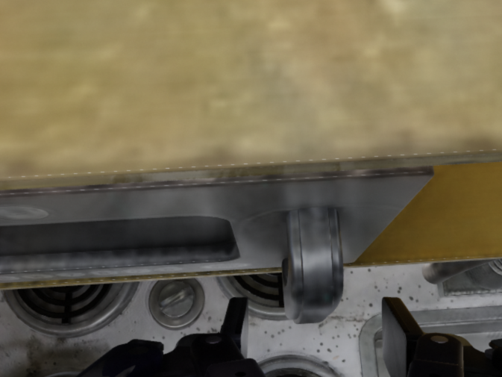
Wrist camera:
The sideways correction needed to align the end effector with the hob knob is one hundred thirteen millimetres left.
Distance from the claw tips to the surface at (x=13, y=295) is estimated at four hundred twenty-three millimetres.
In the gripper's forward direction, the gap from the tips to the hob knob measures three hundred eight millimetres.
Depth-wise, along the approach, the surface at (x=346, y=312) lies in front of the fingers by three hundred twenty-six millimetres.
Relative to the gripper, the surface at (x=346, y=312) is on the right.
